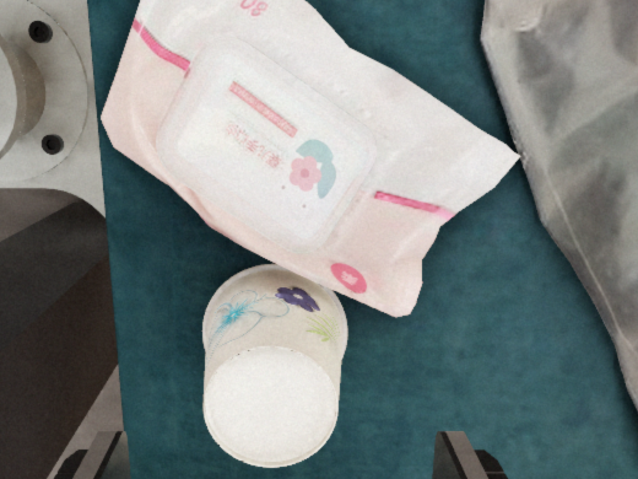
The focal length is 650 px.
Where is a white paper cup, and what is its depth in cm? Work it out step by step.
Position in the image: (247, 319)
Edges: (204, 366), (341, 366)
Size in the image = 341 - 204 = 137 px
Physical size ~ 5.6 cm
Depth = focal length * physical size / size in the image = 650 * 5.6 / 137 = 26.6 cm
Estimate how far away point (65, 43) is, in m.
0.76
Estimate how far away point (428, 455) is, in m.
0.35
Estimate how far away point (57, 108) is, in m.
0.78
